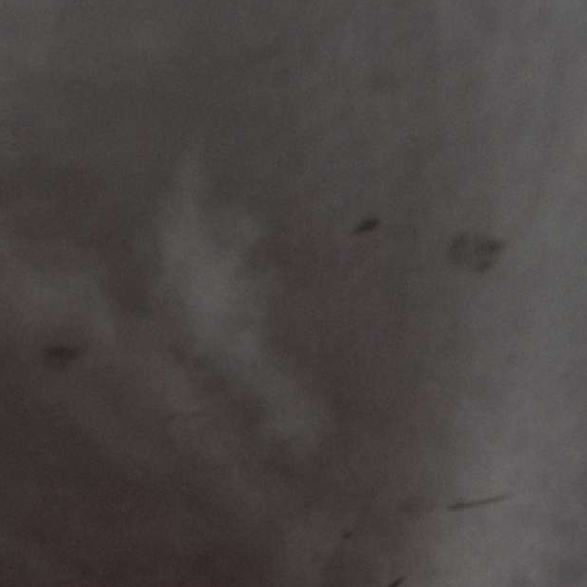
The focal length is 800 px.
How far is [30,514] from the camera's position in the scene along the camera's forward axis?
0.085 m

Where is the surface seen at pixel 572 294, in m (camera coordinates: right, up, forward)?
(0.031, -0.001, 0.098)

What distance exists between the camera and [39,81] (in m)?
0.062

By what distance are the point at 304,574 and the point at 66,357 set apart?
52 mm

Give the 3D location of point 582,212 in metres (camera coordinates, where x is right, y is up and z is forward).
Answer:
(0.030, 0.008, 0.091)

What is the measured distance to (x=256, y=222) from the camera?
76 millimetres

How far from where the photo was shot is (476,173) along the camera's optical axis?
8.3 centimetres

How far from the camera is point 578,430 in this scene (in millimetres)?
113

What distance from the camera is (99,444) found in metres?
0.083

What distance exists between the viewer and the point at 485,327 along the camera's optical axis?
0.095 m

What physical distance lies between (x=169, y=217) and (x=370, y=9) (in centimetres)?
2.3

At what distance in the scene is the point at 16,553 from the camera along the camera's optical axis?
0.285 ft

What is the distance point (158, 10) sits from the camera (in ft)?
0.208

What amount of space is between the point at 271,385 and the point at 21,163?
3.6cm

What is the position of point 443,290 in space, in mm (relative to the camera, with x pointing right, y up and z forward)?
(16, 0, 90)

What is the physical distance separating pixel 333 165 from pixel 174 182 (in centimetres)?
1.5
